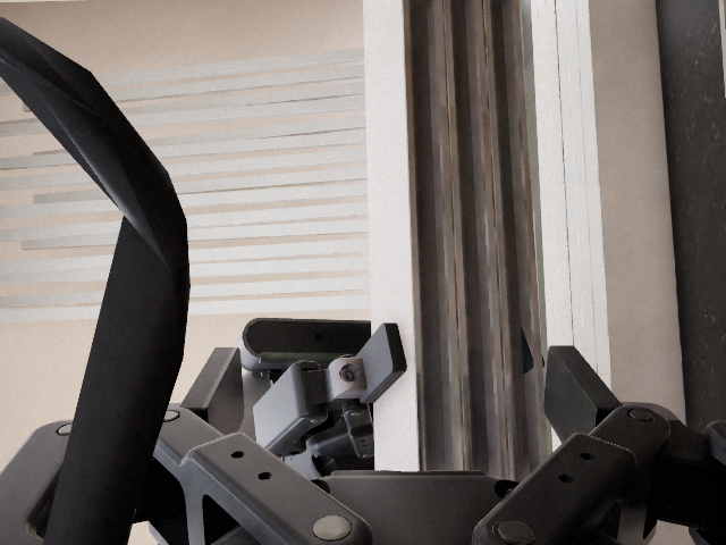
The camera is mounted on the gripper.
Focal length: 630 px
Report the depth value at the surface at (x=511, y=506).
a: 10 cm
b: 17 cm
a: 10 cm
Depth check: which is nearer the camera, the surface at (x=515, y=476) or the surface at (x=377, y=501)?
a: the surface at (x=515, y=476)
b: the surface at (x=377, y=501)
b: the surface at (x=377, y=501)
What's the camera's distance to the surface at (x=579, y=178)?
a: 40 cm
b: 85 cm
a: 40 cm
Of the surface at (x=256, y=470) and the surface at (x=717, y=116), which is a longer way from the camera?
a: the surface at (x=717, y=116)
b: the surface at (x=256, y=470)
a: the surface at (x=717, y=116)
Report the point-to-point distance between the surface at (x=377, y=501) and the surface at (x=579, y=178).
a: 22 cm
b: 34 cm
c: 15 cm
b: 34 cm
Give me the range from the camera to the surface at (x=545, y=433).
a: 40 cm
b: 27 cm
b: 27 cm
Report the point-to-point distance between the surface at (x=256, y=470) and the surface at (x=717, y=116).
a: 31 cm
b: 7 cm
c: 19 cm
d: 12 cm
a: 31 cm
